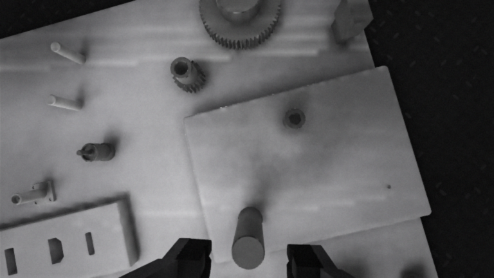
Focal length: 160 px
How broad is the large grey peg at (x=250, y=235)? Reply in plain English.

Looks like 15 millimeters.

Need the closer of the grey stepped cylinder at (x=90, y=150) and the large grey peg at (x=250, y=235) to the camera. Reply in plain English.

Going with the large grey peg.

Estimate the distance between the camera and the small grey gear at (x=187, y=80). Reply in plain English.

It's 117 millimeters away.

Estimate, in the real 3D scene, the distance from the grey stepped cylinder at (x=90, y=150) to the grey socket head screw at (x=294, y=121). Reply in plain English.

It comes to 146 millimeters.

